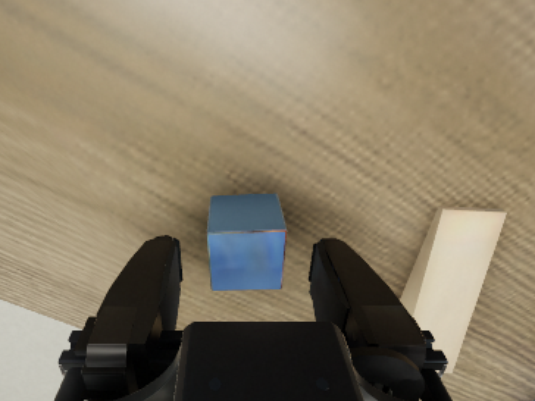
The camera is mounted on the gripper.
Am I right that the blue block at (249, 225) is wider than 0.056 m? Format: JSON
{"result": false}
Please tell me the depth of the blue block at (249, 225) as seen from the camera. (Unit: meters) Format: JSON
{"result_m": 0.132}
